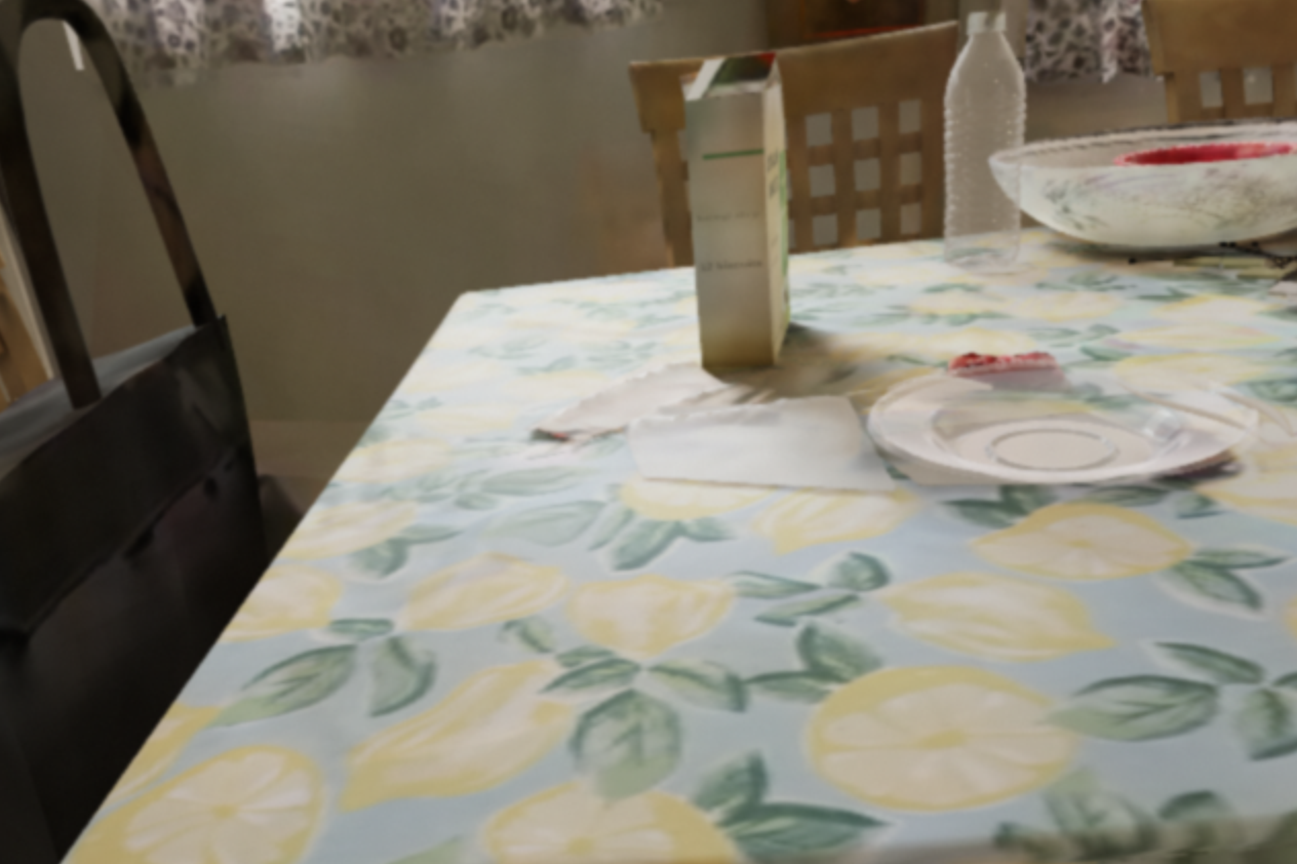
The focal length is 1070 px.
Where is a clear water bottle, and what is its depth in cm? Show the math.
Location: (986, 187)
Edge pixels: (985, 33), (985, 264)
Size in pixels = 264 - 33 = 231 px
Actual size: about 18.0 cm
Depth = focal length * actual size / size in pixels = 1070 * 18.0 / 231 = 83.4 cm
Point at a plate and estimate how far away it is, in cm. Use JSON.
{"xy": [1113, 438], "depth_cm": 52.1}
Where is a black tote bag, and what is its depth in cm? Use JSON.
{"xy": [87, 571], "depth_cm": 61.3}
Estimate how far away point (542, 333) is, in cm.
89.5
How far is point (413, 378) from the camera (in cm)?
80.6
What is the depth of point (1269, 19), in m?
1.245
